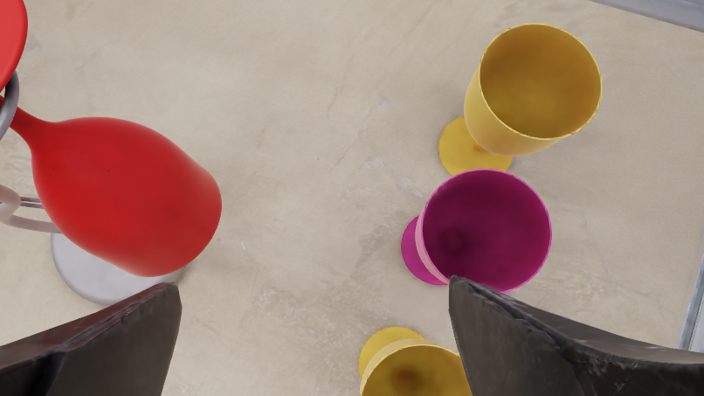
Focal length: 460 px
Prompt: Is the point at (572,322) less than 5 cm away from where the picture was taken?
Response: No.

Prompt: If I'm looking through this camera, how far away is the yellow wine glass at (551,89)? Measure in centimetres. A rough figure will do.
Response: 38

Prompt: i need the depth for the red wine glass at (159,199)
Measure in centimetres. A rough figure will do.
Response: 23

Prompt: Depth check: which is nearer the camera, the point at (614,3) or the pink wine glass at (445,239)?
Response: pink wine glass at (445,239)

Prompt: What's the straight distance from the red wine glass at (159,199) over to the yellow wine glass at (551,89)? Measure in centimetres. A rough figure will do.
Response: 31

